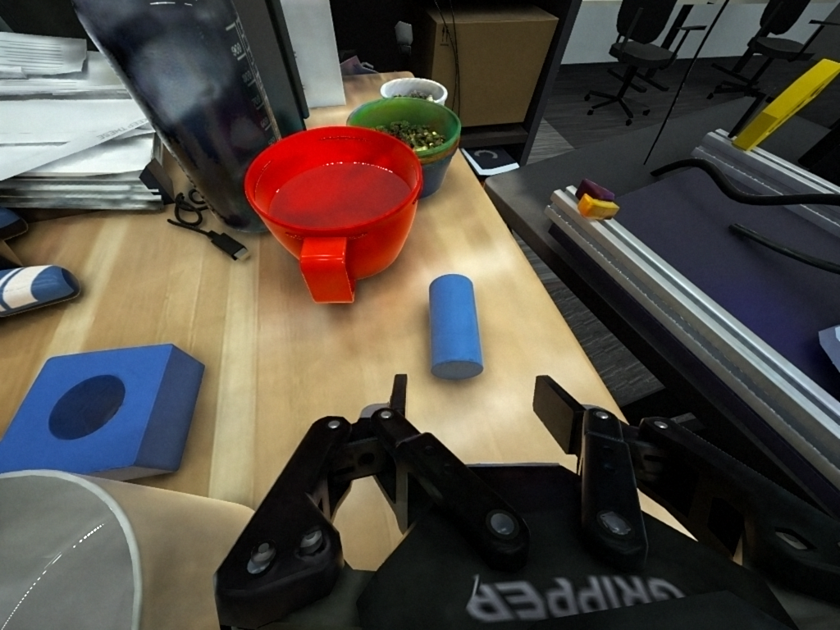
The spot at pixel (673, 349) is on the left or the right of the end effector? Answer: Right.
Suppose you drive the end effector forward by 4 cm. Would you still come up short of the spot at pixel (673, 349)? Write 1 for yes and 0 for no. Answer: 1
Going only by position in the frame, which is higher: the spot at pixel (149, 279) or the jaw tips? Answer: The spot at pixel (149, 279).
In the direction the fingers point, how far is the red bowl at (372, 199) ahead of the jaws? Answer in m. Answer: 0.131 m.
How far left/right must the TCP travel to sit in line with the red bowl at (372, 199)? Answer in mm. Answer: 68 mm to the left.
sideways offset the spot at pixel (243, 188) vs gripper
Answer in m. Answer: 0.182 m to the left.
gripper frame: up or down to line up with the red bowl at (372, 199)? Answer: Up.
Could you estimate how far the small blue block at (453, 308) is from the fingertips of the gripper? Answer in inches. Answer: 2.7 in.
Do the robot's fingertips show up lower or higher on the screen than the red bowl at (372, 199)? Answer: Lower.
